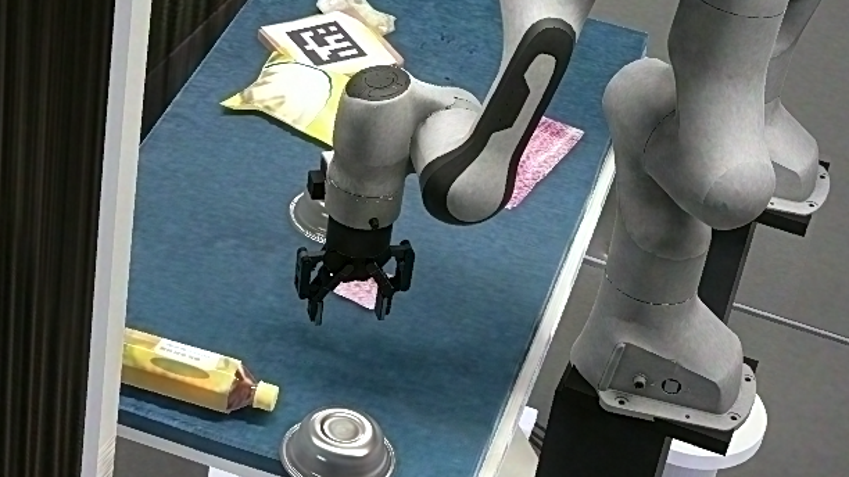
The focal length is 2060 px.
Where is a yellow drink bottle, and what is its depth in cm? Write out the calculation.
Location: (189, 366)
Edge pixels: (179, 399), (194, 348)
Size in pixels = √((194 - 179)² + (399 - 348)²) = 53 px
Actual size ≈ 6.2 cm
Distance = focal length · actual size / size in pixels = 2060 · 6.2 / 53 = 241.0 cm
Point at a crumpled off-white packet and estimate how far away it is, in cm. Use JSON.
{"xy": [325, 3], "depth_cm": 318.2}
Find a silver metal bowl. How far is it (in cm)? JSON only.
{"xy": [315, 444], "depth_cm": 231.9}
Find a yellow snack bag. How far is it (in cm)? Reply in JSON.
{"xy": [303, 88], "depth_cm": 291.7}
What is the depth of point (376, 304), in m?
2.467
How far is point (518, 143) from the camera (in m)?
2.204
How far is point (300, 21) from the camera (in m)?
3.138
